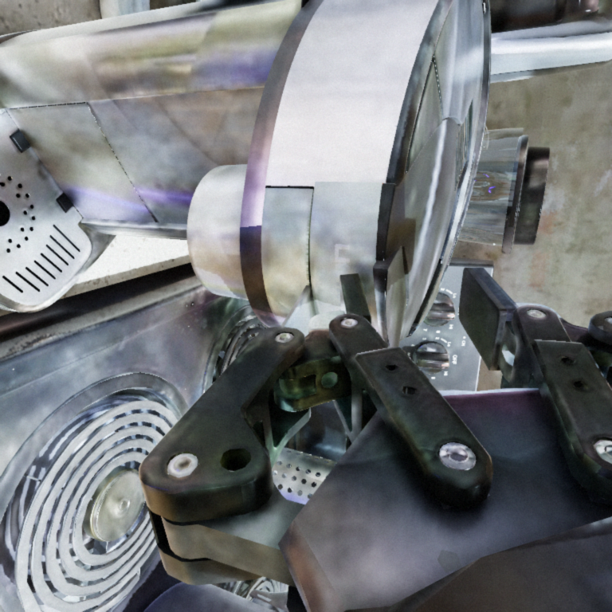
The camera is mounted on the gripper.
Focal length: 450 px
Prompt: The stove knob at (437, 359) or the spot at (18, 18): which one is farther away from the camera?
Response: the stove knob at (437, 359)

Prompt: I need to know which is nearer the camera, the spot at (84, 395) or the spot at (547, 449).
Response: the spot at (547, 449)

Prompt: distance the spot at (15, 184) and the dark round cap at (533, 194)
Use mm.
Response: 508 millimetres

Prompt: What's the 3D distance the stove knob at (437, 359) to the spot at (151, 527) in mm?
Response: 414 millimetres

